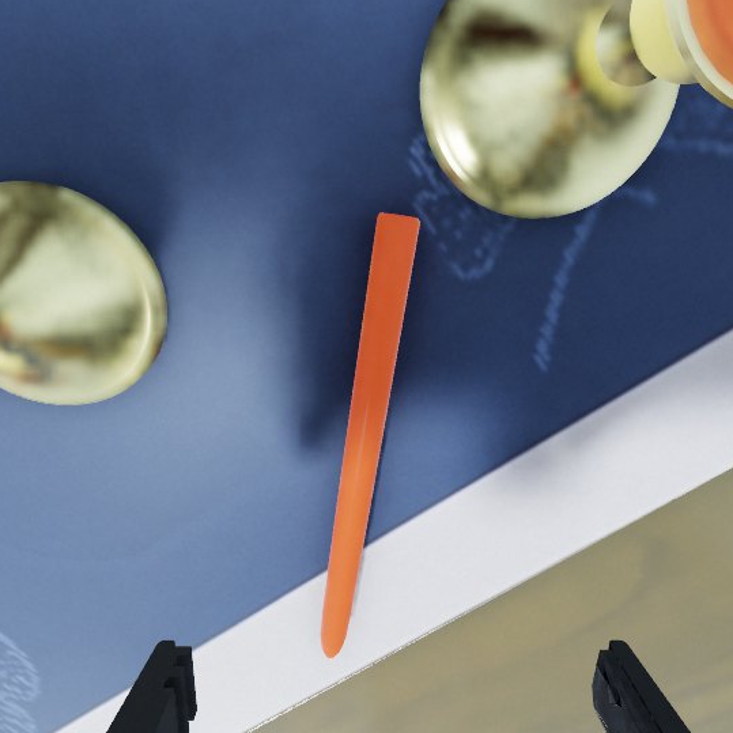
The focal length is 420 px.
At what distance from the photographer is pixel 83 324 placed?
0.113 metres

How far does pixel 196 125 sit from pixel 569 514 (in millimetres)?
174

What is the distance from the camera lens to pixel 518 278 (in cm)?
12.3

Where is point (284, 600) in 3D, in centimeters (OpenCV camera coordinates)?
(-3.1, 8.7, 17.2)

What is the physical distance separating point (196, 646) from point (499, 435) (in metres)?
0.146

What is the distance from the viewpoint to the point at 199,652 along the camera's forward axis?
0.598 ft

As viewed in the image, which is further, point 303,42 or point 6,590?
point 6,590

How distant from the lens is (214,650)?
0.598ft

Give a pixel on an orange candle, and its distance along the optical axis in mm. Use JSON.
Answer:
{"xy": [389, 294], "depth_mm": 112}

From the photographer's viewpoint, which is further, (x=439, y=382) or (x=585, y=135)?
(x=439, y=382)

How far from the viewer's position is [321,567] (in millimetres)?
166

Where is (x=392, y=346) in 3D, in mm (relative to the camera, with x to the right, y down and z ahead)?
(8, -6, 119)

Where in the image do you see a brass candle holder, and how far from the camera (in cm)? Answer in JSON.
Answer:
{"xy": [44, 274], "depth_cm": 10.6}

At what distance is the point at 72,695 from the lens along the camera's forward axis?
19.1 cm

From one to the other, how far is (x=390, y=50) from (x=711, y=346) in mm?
131

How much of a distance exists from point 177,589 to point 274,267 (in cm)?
12.9

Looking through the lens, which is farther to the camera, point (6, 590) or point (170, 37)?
point (6, 590)

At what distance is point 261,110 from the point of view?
10.4 centimetres

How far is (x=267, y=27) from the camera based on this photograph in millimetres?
96
